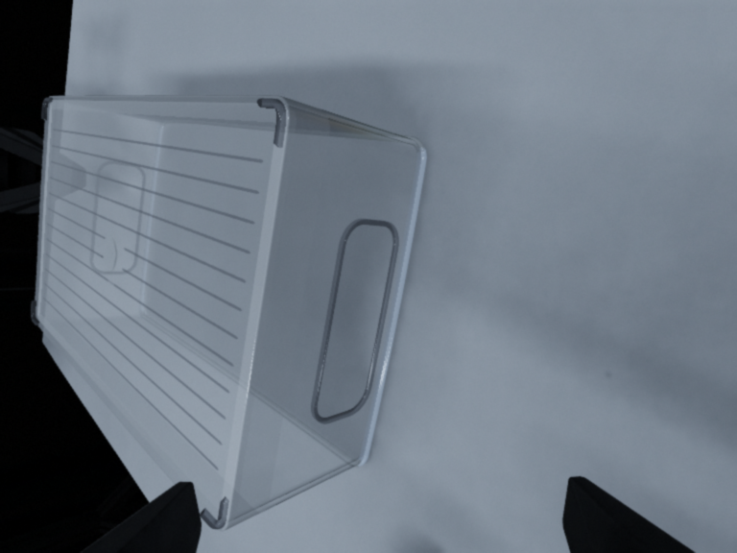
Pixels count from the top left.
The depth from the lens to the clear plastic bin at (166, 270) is 191 mm.
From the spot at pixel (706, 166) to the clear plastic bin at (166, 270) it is 194 mm.
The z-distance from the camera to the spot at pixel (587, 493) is 89 mm.
